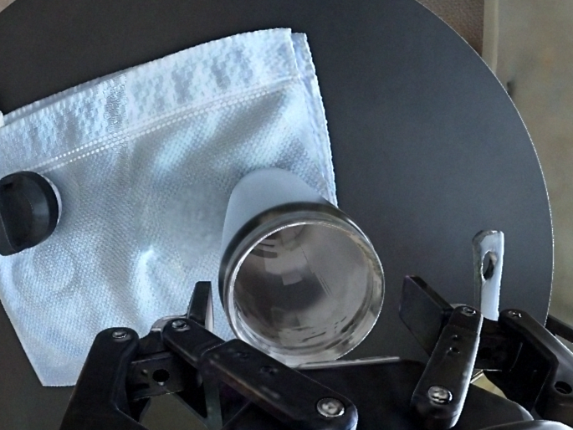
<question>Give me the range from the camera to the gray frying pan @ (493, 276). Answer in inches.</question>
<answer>12.4 in</answer>
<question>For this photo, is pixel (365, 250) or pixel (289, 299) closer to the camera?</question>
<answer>Pixel (365, 250)</answer>
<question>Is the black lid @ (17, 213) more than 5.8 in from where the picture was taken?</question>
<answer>Yes</answer>
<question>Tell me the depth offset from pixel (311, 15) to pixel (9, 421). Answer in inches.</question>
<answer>2.0 in</answer>
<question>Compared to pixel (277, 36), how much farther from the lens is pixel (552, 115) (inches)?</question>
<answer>18.7 in</answer>
